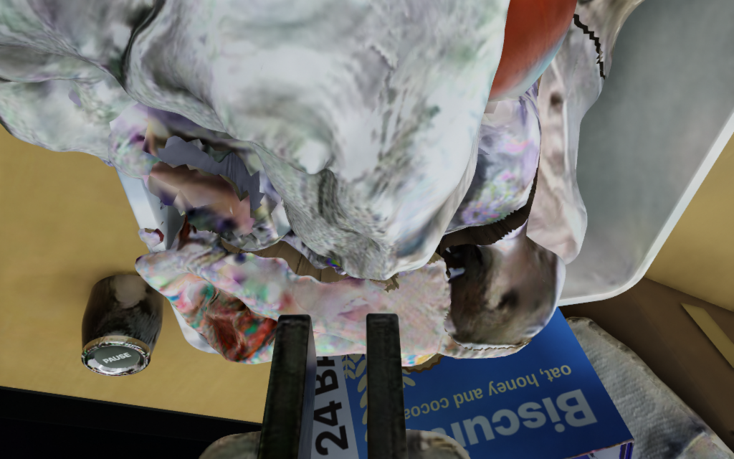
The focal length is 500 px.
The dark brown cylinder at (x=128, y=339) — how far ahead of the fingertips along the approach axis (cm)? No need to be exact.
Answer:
Something like 17 centimeters.
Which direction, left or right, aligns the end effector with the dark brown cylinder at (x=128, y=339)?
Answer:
I'd say left.
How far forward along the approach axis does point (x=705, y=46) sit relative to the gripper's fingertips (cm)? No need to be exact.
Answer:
Looks like 18 centimeters.
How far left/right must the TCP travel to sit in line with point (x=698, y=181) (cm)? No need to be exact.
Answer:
Close to 19 centimeters to the right.
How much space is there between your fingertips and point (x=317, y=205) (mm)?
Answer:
About 48 millimeters.
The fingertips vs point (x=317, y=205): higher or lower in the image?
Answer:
The fingertips are lower in the image.
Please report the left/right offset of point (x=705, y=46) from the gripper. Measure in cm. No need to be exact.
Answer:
Roughly 18 centimeters to the right for point (x=705, y=46).
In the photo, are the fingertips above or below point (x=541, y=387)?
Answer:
In the photo, the fingertips are above point (x=541, y=387).
